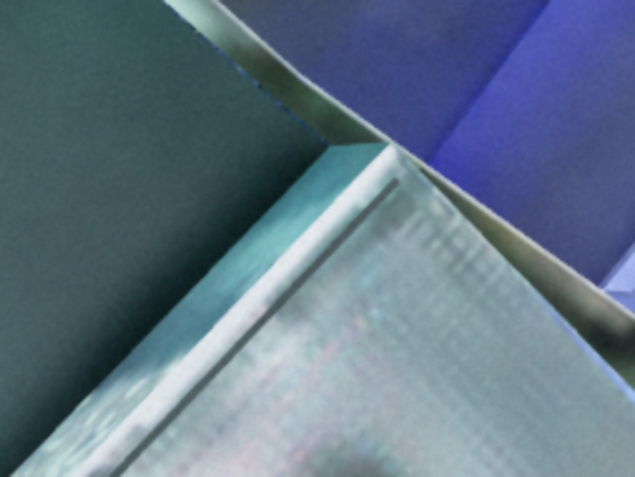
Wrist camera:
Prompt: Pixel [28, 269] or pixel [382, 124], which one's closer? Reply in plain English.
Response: Looking at pixel [382, 124] and pixel [28, 269], the camera sits closer to pixel [28, 269].

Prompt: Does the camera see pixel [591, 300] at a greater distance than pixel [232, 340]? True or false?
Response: True.

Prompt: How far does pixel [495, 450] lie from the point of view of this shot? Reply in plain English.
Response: The range from the camera to pixel [495, 450] is 0.224 m.

